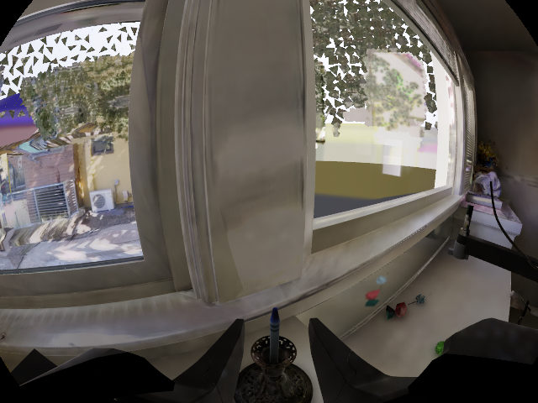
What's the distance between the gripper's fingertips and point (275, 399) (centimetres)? Around 14.9 centimeters to point (275, 399).
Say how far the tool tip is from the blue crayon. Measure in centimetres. My estimate: 7.1 centimeters.
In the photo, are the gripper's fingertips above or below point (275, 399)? In the photo, the gripper's fingertips are above point (275, 399).
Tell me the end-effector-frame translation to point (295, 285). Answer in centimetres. You'd move 3.3 centimeters right, 8.3 centimeters down and 16.8 centimeters forward.
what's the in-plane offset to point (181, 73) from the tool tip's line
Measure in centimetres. 9.8 centimeters left and 18.8 centimeters up, roughly.
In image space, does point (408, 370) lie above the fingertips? No.
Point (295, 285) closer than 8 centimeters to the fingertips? No
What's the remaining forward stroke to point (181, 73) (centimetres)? Approx. 11.7 centimeters.
